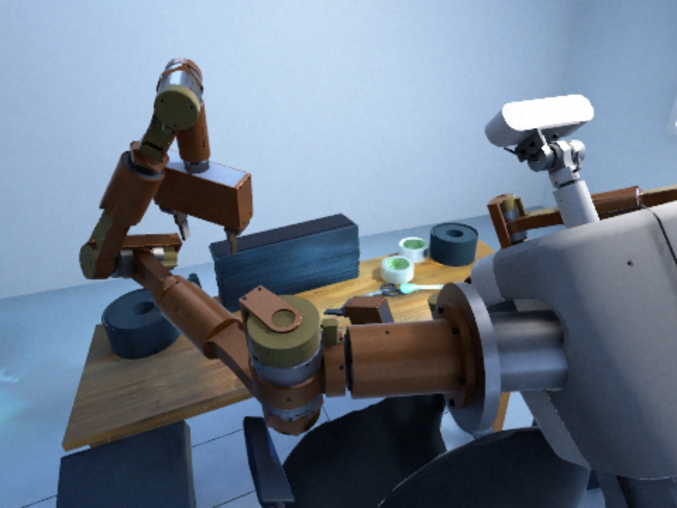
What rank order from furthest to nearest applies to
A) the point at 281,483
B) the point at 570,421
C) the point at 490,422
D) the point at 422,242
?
the point at 422,242 > the point at 281,483 > the point at 570,421 > the point at 490,422

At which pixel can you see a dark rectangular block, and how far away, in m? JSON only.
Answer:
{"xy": [312, 227], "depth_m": 1.321}

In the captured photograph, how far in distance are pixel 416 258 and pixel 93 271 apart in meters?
1.047

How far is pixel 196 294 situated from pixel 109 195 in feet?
0.591

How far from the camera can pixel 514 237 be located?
1007 millimetres

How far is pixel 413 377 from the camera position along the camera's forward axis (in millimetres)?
453

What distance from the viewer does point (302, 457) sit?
1142 millimetres

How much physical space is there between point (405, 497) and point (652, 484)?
278mm

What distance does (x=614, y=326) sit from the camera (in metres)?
0.445

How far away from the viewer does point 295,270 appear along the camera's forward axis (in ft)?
4.285

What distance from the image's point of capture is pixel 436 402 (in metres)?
1.209

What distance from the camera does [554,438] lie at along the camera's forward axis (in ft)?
1.719

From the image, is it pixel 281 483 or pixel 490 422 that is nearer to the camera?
pixel 490 422

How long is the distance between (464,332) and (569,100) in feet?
1.253

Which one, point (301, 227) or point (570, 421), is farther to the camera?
point (301, 227)

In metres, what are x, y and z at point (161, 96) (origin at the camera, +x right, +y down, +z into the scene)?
(-0.195, -0.172, 0.470)

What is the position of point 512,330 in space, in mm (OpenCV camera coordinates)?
(189, 84, 467)

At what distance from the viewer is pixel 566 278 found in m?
0.452
